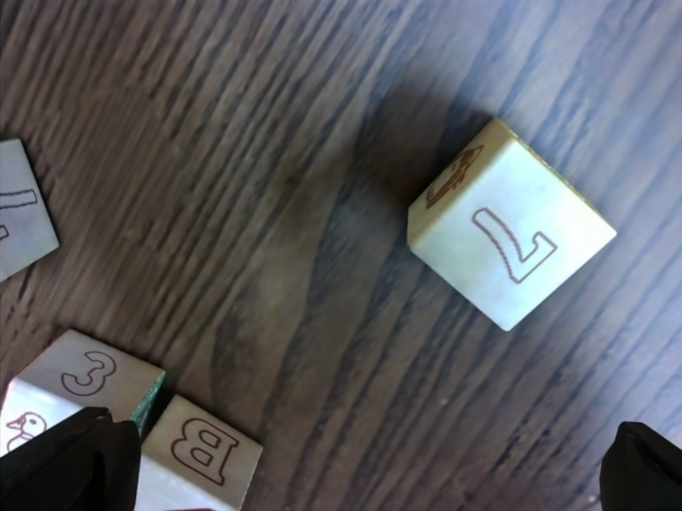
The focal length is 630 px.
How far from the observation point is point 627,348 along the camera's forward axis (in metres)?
0.165

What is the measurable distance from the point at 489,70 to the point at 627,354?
82 mm

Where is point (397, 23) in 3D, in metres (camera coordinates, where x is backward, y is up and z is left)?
(-0.144, 0.053, -0.013)

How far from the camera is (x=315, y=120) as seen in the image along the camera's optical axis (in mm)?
154

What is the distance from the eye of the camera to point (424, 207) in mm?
140

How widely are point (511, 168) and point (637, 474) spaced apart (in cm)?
6.1

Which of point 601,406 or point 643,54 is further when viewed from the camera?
point 601,406

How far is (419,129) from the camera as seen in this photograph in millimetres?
152

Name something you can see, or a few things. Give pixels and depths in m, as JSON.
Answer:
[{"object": "white cube", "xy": [493, 254], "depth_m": 0.129}]

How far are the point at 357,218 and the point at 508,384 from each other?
0.062 m

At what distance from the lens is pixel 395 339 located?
172 mm

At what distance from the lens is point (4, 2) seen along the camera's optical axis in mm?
153

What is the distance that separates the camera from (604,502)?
91 millimetres

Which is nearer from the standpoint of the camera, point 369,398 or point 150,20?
point 150,20

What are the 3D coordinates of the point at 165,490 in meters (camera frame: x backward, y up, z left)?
(-0.160, -0.060, 0.044)

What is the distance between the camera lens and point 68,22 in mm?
153

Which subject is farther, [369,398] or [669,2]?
[369,398]

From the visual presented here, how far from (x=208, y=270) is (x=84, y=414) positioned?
0.286ft
